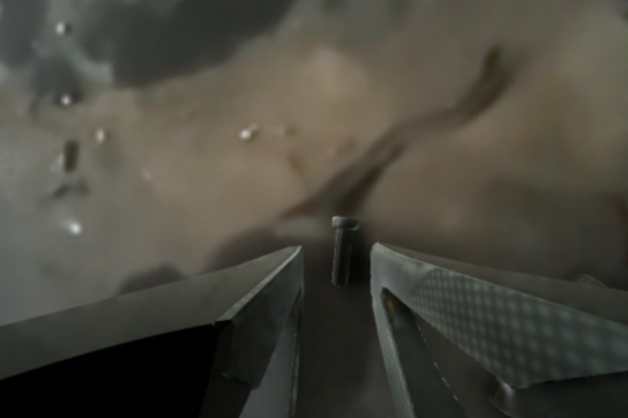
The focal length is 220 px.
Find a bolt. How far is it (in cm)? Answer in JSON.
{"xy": [339, 222], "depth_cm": 7.6}
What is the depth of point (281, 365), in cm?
5.0
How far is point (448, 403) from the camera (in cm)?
4.5
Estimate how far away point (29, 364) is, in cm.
1.1
